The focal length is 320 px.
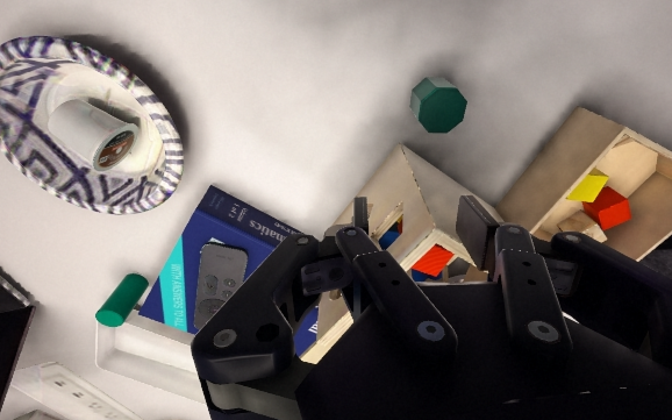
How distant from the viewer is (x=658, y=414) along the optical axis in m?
0.034

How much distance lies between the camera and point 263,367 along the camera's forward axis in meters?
0.075

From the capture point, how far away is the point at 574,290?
0.115m

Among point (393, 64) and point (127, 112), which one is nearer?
point (393, 64)

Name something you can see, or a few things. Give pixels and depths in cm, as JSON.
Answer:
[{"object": "coffee pod", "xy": [95, 129], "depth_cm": 26.6}, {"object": "blue book", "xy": [170, 307], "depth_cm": 37.5}, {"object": "green cylinder", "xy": [133, 290], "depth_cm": 39.1}, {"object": "green block", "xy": [440, 116], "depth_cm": 25.6}, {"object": "red block", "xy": [616, 212], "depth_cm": 31.4}]

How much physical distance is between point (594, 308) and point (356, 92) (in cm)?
23.6

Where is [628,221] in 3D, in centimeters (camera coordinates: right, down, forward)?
(31.4, 1.3, 32.9)

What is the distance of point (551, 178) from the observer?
0.288 meters

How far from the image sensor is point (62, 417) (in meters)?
0.611

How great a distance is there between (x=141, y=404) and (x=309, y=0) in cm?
69.5

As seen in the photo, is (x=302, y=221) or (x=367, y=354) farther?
(x=302, y=221)

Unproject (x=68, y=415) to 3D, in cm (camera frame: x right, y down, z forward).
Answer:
(-49.0, 37.7, 60.7)

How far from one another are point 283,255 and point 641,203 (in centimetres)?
40.2

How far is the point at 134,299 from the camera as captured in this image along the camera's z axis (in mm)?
388

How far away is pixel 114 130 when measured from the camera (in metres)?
0.268

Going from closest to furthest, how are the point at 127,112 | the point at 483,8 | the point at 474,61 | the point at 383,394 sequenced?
the point at 383,394 → the point at 483,8 → the point at 474,61 → the point at 127,112

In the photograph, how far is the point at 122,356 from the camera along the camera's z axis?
1.551 feet

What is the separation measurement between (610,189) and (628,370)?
34.8cm
